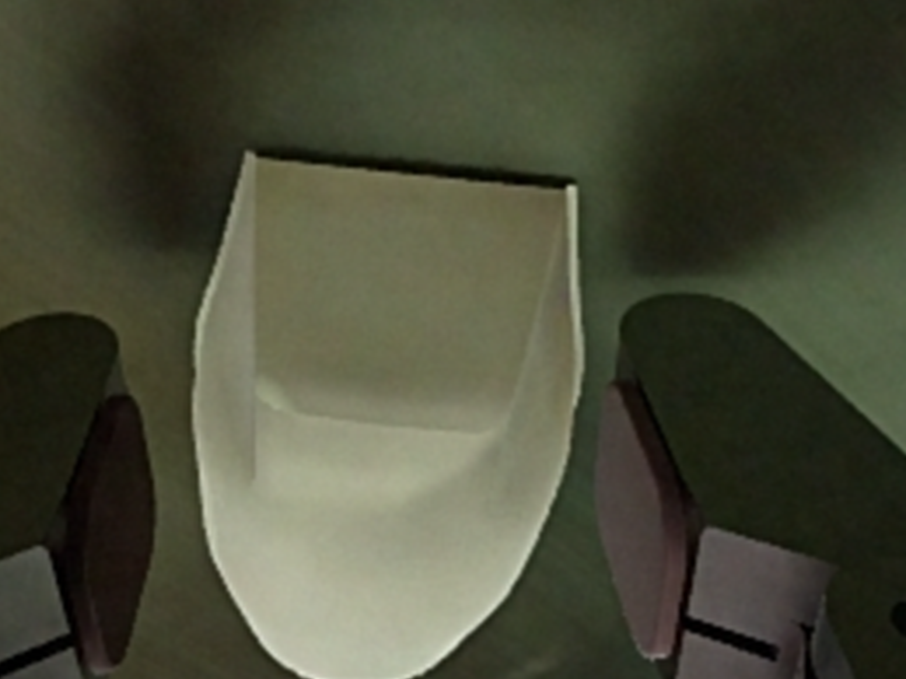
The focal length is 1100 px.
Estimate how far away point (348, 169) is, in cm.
18.8
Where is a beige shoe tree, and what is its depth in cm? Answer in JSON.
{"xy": [327, 484], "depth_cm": 17.0}
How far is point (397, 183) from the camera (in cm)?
18.6
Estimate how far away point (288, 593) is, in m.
0.210
